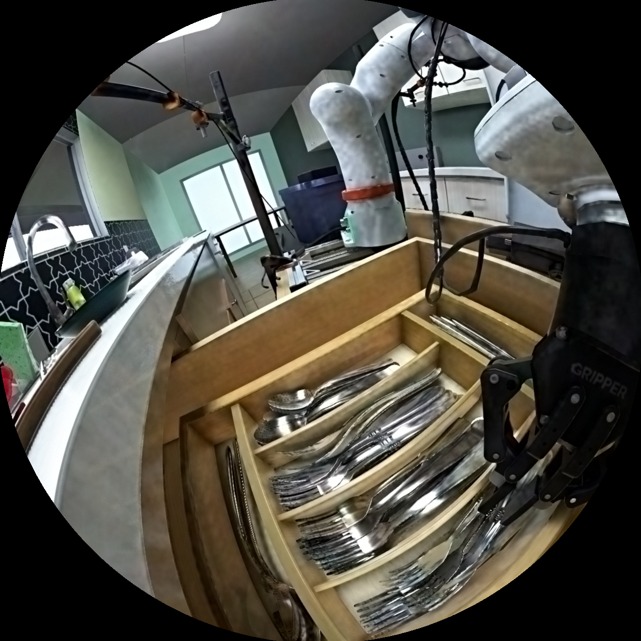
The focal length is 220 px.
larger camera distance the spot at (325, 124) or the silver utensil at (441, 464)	spot at (325, 124)
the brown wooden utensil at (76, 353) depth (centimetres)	7.9
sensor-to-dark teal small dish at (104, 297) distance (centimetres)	14.3
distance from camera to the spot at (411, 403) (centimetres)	18.2
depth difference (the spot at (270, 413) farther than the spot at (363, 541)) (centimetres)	12.2
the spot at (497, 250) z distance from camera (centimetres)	13.7
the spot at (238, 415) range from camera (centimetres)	20.4
